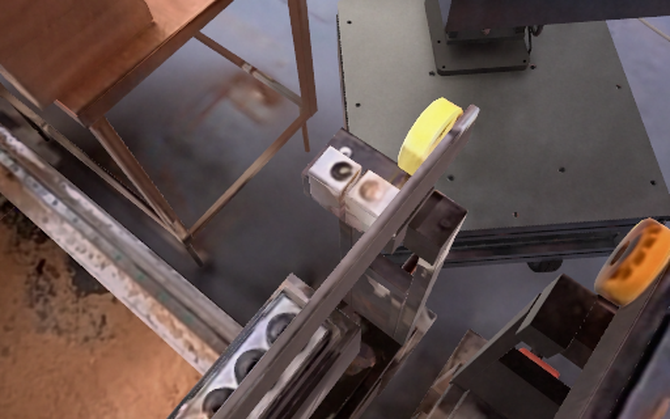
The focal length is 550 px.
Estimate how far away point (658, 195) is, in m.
0.892
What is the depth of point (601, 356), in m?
0.272
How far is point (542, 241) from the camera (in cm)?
102.0
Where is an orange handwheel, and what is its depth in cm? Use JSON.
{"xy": [635, 266], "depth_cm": 28.0}
